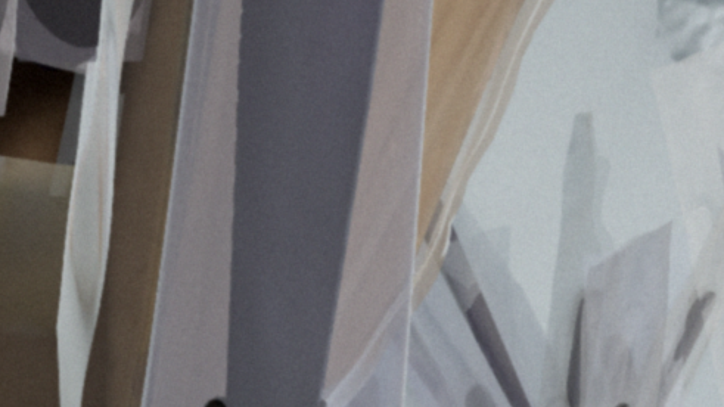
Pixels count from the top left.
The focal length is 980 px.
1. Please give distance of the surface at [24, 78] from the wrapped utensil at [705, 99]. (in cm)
21.9 centimeters
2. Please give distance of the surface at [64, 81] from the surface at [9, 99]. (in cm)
1.6 centimeters
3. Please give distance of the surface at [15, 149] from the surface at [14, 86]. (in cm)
1.9 centimeters
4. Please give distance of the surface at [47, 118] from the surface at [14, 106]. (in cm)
1.0 centimeters
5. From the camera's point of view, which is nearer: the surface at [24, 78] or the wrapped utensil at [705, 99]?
The surface at [24, 78]
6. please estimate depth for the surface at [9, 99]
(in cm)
27.9 centimeters
